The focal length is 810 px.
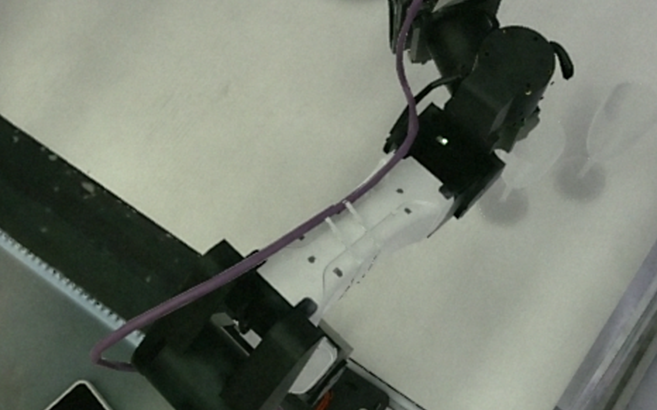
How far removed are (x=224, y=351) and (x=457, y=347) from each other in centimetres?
44.3

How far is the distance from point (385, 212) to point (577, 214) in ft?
1.480

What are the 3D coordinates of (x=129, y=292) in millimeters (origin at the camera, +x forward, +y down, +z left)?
(954, 103, 236)

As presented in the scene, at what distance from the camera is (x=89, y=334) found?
37.23 inches

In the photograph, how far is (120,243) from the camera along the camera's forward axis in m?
0.979

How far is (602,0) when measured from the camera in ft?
3.420

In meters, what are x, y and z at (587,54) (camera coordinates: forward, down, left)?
(1.022, -0.187, -0.320)

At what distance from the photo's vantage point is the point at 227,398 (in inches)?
20.34

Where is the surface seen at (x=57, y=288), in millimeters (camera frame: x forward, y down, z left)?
(964, 100, 325)

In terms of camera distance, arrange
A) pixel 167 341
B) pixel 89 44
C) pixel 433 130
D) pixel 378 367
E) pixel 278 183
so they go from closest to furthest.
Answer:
pixel 167 341 < pixel 433 130 < pixel 378 367 < pixel 278 183 < pixel 89 44

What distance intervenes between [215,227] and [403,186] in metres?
0.418

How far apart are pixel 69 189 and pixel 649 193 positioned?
2.287ft

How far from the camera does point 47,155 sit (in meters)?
1.017

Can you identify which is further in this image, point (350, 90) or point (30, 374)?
point (350, 90)

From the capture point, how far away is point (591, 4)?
1041mm

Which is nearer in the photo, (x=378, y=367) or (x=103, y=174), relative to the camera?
(x=378, y=367)

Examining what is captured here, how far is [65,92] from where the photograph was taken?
1039mm

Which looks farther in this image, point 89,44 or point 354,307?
point 89,44

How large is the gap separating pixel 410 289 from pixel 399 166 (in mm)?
350

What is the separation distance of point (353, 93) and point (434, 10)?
14.29 inches

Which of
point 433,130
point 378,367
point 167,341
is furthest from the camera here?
point 378,367

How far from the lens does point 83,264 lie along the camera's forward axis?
96.6 centimetres

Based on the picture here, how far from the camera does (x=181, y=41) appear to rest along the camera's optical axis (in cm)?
105.3
